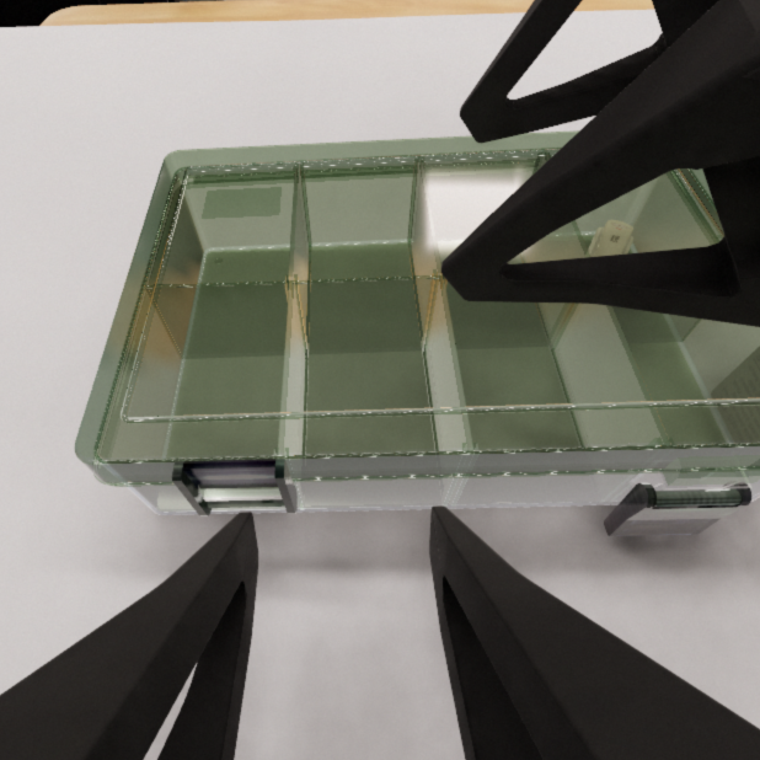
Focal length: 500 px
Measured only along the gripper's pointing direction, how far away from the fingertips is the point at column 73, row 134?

Approx. 244 mm.

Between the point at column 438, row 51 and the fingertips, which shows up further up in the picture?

The point at column 438, row 51 is further up in the picture.

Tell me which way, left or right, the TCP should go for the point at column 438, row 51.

Right!

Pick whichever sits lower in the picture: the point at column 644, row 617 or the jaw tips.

The point at column 644, row 617 is lower in the picture.

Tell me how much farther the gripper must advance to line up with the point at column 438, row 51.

313 mm more.

